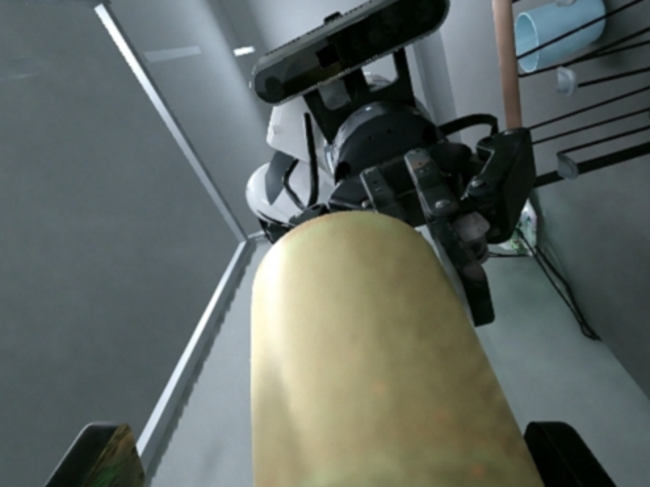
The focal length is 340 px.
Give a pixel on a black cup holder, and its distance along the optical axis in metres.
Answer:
[510, 83], 0.312 metres

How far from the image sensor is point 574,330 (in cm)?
77.5

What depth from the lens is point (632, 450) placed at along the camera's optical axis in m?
0.568

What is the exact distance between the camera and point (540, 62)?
1.479 feet

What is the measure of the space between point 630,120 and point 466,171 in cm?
42.0

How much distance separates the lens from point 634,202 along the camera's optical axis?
18.88 inches

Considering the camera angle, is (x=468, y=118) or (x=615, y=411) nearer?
(x=468, y=118)

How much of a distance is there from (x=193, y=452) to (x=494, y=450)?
1058mm

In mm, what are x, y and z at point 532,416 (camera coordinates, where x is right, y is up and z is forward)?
(403, -337, 665)

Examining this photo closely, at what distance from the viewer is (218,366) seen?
3.745ft

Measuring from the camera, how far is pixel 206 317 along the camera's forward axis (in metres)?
1.338

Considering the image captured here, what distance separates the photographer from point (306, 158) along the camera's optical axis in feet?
0.902

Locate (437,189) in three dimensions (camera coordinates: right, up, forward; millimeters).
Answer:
(49, 23, 148)

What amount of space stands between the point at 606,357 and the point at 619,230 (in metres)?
0.325

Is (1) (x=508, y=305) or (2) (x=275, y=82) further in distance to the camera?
(1) (x=508, y=305)

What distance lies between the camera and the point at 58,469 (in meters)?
0.060

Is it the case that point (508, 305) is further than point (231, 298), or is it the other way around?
point (231, 298)

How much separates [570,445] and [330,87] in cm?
24.2
